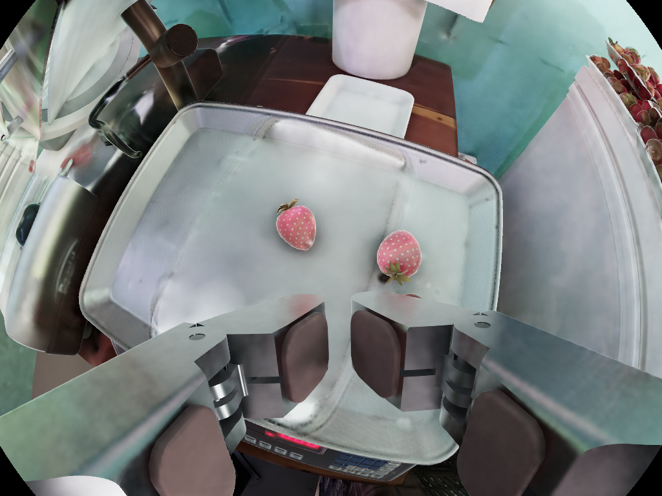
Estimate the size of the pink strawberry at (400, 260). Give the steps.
True span ≈ 3.4 cm
Endpoints: (391, 233), (408, 281)
Apparent span = √((408 - 391)² + (281 - 233)²) = 51 px
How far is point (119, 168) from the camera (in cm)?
25.5
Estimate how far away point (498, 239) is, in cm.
17.9
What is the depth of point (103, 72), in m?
0.238
